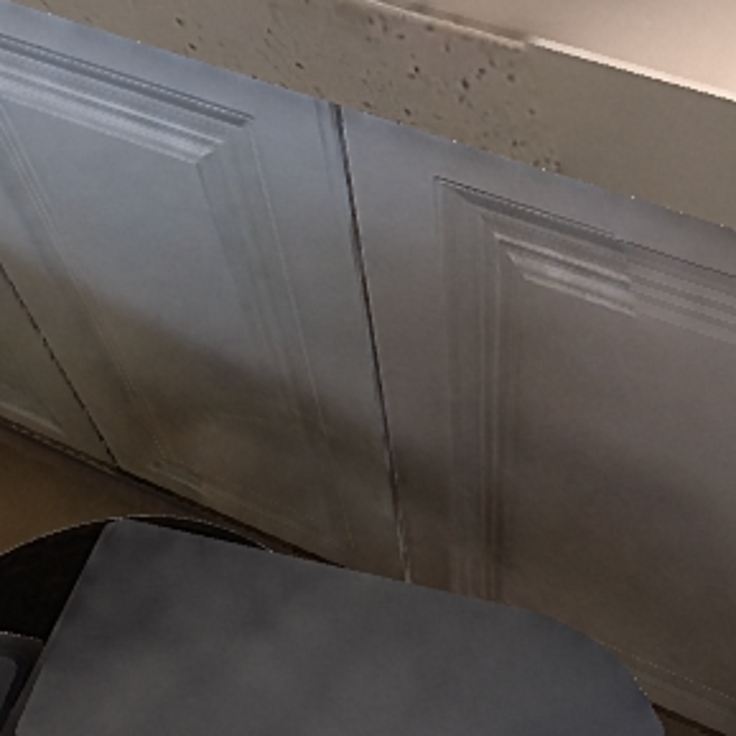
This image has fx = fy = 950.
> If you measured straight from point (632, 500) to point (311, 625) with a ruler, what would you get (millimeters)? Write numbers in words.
four hundred eight millimetres
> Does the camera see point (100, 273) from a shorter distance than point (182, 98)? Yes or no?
no
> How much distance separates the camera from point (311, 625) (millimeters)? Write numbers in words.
two hundred seventy millimetres
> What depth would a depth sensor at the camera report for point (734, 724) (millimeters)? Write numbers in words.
eight hundred forty-one millimetres
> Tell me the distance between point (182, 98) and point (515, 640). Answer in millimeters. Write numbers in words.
three hundred seventy-five millimetres
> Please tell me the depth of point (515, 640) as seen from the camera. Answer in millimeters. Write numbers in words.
two hundred eighty-three millimetres
